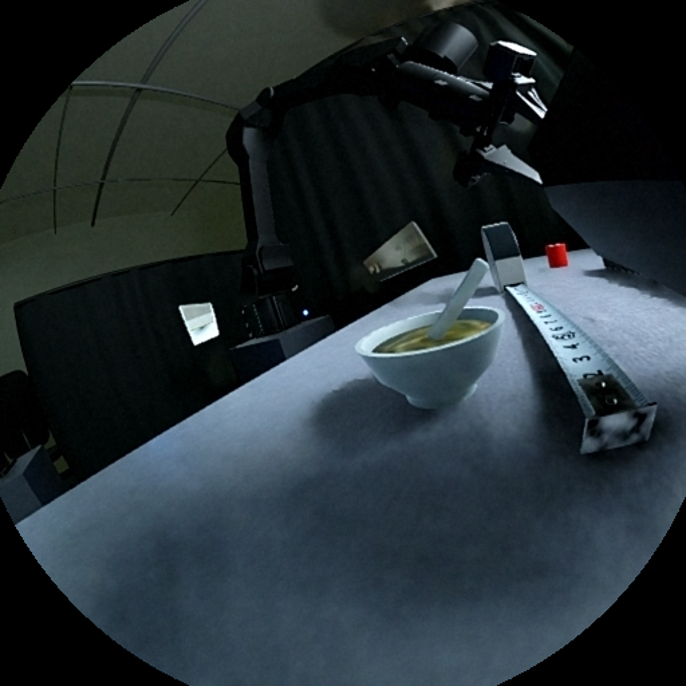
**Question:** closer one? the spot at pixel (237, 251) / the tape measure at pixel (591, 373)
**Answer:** The tape measure at pixel (591, 373)

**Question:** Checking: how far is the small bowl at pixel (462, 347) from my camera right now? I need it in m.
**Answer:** Around 0.049 metres

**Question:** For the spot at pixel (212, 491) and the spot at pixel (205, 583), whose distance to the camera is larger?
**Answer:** The spot at pixel (212, 491)

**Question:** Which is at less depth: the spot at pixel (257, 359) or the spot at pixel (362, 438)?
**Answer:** The spot at pixel (362, 438)

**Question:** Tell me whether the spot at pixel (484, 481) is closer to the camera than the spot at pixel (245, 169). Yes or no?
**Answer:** Yes

